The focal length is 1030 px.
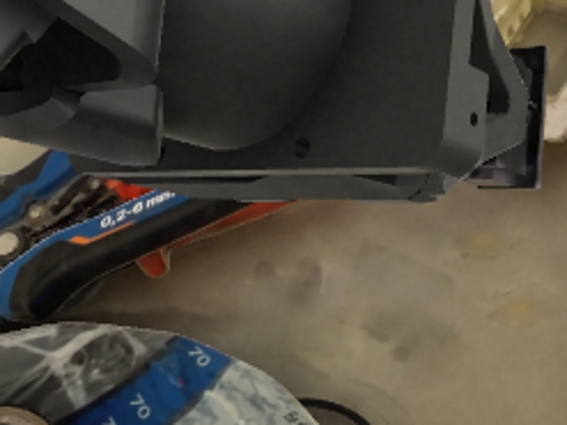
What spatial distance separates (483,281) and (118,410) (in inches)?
5.91

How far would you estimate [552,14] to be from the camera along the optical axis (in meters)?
0.50

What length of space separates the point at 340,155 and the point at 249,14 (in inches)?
1.21

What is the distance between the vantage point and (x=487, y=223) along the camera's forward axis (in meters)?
0.43

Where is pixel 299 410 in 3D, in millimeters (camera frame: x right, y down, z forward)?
(5, 67, 350)

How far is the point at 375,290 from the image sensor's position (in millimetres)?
413

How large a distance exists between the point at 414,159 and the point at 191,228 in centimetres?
23.6

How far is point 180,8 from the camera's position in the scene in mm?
163

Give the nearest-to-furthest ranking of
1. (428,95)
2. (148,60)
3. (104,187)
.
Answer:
1. (148,60)
2. (428,95)
3. (104,187)

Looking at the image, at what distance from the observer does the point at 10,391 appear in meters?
0.37

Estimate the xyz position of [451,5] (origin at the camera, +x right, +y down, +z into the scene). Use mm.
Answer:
(28, -35, 174)

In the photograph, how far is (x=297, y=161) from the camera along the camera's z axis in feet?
0.63

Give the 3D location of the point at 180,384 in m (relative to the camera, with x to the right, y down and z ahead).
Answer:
(-0.036, 0.061, 0.365)

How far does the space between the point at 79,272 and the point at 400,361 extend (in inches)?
5.09

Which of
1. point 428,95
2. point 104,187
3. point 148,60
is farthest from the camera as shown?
point 104,187

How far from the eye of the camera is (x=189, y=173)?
0.21 m

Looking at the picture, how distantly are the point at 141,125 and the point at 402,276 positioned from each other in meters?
0.26

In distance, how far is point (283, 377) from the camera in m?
0.39

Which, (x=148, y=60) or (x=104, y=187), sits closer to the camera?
(x=148, y=60)

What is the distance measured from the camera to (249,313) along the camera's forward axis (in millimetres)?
415

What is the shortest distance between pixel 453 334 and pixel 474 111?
22.8cm

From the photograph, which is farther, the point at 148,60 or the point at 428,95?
the point at 428,95
